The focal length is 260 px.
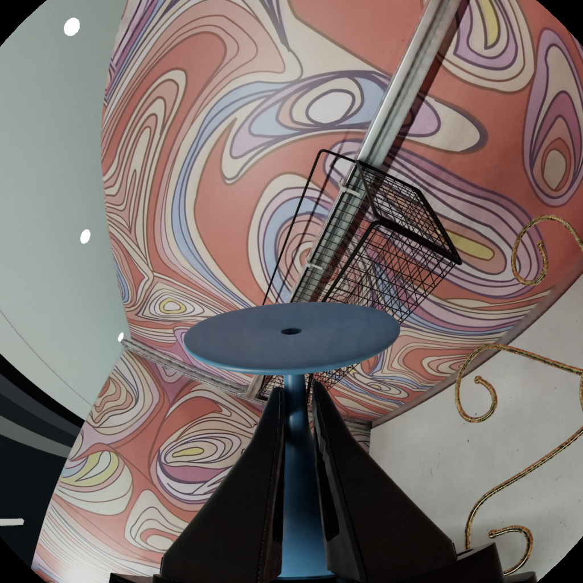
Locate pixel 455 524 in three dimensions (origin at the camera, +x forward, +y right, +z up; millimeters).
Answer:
(302, 330, -467)

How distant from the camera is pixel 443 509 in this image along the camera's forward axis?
1.167ft

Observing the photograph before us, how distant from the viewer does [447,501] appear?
362 millimetres

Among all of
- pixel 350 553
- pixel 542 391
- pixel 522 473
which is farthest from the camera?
pixel 542 391

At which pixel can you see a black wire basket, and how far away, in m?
(419, 239), 0.170 m

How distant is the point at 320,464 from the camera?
0.267 feet

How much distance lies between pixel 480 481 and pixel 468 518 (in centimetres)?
41.5

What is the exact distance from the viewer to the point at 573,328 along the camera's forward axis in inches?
10.16

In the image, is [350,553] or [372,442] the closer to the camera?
[350,553]

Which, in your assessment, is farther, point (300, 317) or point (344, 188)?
point (344, 188)

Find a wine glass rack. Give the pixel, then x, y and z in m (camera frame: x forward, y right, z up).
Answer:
(534,357), at (0.110, 0.152, -0.041)

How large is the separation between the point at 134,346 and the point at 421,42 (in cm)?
103.2

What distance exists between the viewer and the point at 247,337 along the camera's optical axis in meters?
0.08

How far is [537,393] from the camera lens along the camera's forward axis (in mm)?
293

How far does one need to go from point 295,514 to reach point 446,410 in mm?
610

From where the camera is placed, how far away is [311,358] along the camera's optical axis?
60mm

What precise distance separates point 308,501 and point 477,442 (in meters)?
0.53

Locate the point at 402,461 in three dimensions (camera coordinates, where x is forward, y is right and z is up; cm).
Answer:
(57.6, 30.8, -47.1)

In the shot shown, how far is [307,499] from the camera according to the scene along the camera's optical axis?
3.29 inches
